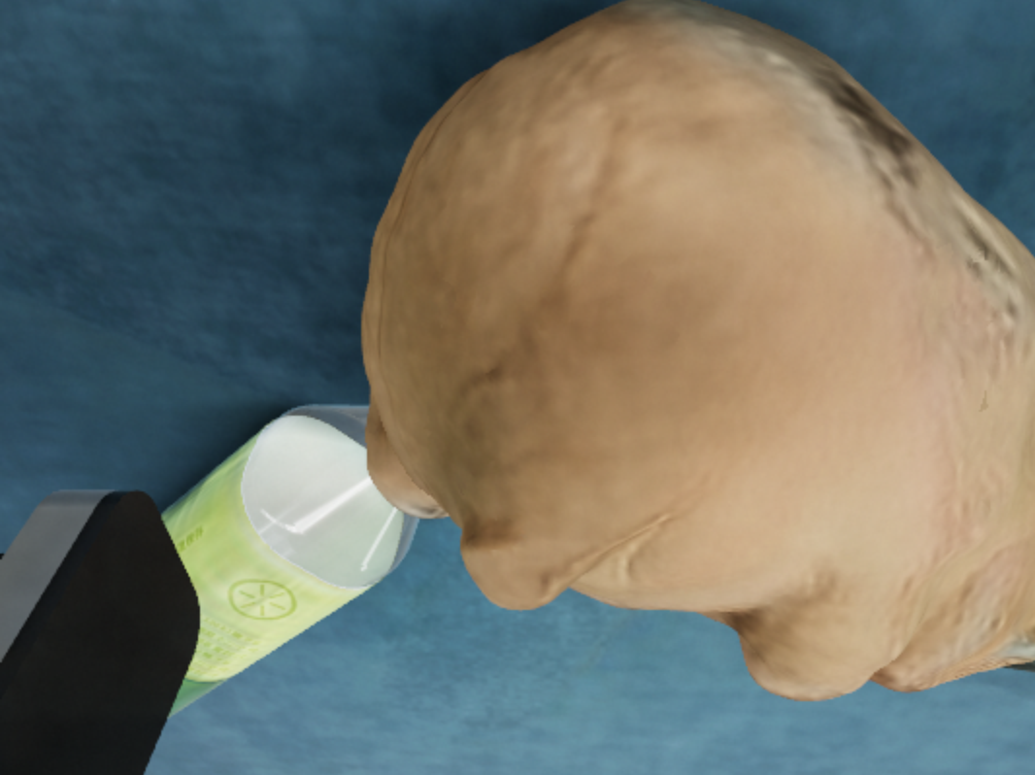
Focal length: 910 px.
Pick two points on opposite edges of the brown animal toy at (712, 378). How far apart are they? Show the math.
True size ~ 17.1 cm
Edges: (438, 109), (1003, 665)
Apparent size = sqrt((1003 - 438)**2 + (665 - 109)**2) = 793 px
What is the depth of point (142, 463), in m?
0.335
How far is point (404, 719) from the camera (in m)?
0.453
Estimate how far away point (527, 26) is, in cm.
23.0
